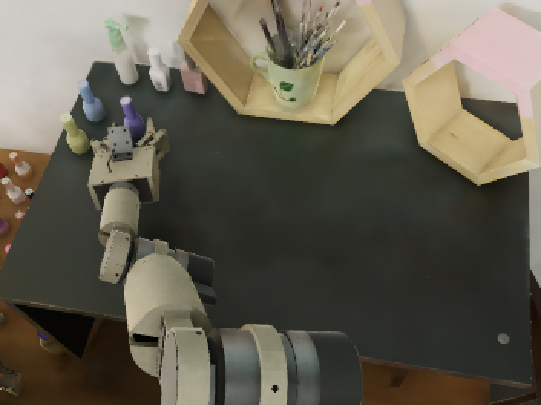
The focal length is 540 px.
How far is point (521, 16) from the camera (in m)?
0.739
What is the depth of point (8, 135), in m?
1.238
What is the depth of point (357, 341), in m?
0.701
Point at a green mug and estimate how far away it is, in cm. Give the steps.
Pixel: (301, 94)
Endpoints: (251, 55), (317, 86)
Size in pixels = √((317 − 251)² + (86 − 55)²) = 73 px
Real size ≈ 10.9 cm
Depth = focal length × real size ÷ size in pixels = 540 × 10.9 ÷ 73 = 80.6 cm
